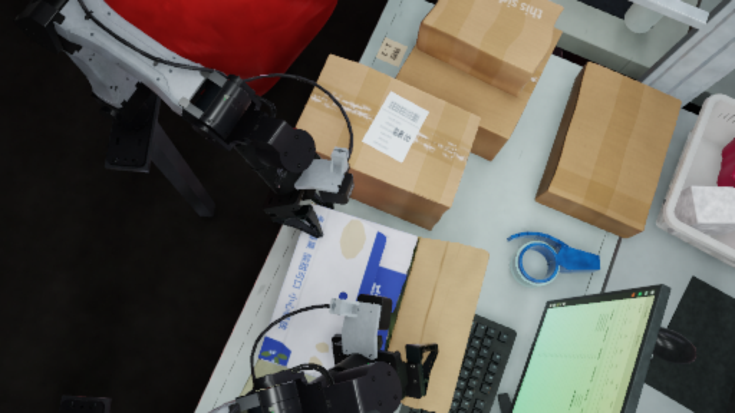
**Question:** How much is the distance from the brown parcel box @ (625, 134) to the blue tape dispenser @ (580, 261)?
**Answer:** Around 25.6 cm.

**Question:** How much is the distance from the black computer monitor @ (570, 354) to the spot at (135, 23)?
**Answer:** Around 130.2 cm.

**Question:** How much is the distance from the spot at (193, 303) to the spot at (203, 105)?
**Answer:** Around 116.9 cm.

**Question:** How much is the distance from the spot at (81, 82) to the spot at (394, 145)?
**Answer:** Around 140.4 cm.

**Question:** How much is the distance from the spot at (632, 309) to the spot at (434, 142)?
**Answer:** Around 39.5 cm.

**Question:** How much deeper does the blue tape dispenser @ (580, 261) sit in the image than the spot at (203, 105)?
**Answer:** Around 34.4 cm.

